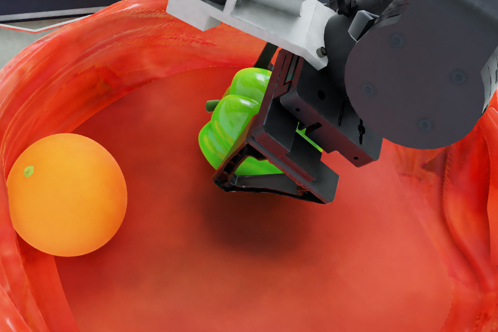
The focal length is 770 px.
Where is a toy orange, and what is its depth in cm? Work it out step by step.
Location: (83, 212)
Endpoints: (60, 133), (74, 256)
Size in the image = √((74 − 60)² + (256 − 133)²) = 124 px
Real size ≈ 7.5 cm
Depth = focal length × real size ÷ size in the image = 770 × 7.5 ÷ 124 = 46.6 cm
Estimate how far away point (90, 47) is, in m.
0.482
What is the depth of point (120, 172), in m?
0.478
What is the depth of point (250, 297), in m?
0.498
